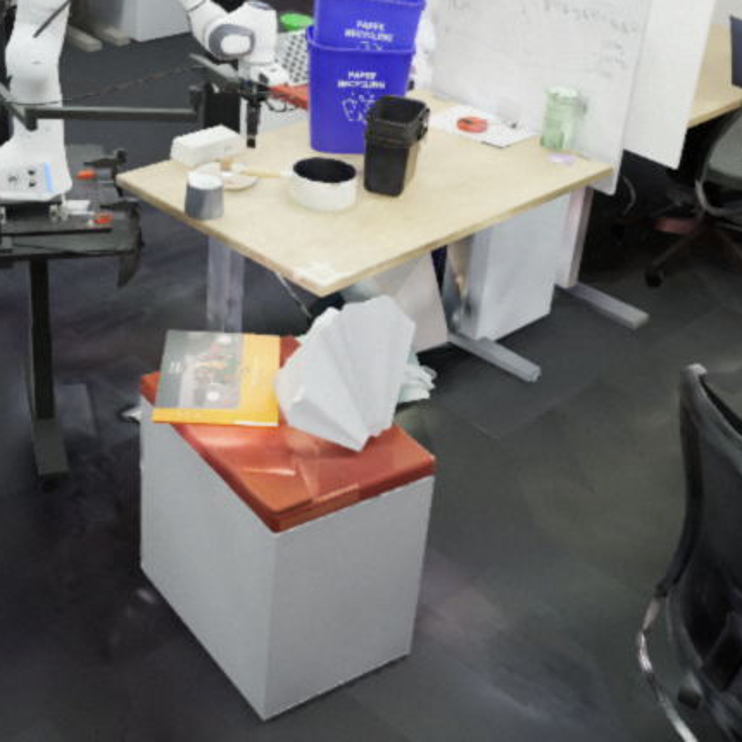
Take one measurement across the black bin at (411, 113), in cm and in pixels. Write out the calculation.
Actual size ≈ 15.7 cm
Edge pixels: (366, 112), (427, 124)
Size in the image = √((427 − 366)² + (124 − 112)²) = 62 px
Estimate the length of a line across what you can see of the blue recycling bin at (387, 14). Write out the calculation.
Actual size ≈ 27.5 cm
Edge pixels: (314, 10), (420, 15)
Size in the image = √((420 − 314)² + (15 − 10)²) = 106 px
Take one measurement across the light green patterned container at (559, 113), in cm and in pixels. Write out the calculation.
Actual size ≈ 18.5 cm
Edge pixels: (554, 151), (563, 86)
Size in the image = √((563 − 554)² + (151 − 86)²) = 66 px
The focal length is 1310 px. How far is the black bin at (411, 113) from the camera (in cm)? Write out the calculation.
Depth = focal length × actual size ÷ size in the image = 1310 × 15.7 ÷ 62 = 331.7 cm
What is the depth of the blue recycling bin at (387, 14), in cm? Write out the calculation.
Depth = focal length × actual size ÷ size in the image = 1310 × 27.5 ÷ 106 = 339.9 cm
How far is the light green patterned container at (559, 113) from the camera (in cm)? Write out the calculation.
Depth = focal length × actual size ÷ size in the image = 1310 × 18.5 ÷ 66 = 367.2 cm
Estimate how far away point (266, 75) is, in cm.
311.0
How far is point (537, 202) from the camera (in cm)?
345.4
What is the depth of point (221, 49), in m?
3.050
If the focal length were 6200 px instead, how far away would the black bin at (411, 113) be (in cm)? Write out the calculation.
Depth = focal length × actual size ÷ size in the image = 6200 × 15.7 ÷ 62 = 1570.0 cm
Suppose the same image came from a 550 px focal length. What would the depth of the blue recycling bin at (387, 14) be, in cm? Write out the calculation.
Depth = focal length × actual size ÷ size in the image = 550 × 27.5 ÷ 106 = 142.7 cm
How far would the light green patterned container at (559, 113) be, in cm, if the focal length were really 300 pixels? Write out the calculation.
Depth = focal length × actual size ÷ size in the image = 300 × 18.5 ÷ 66 = 84.1 cm
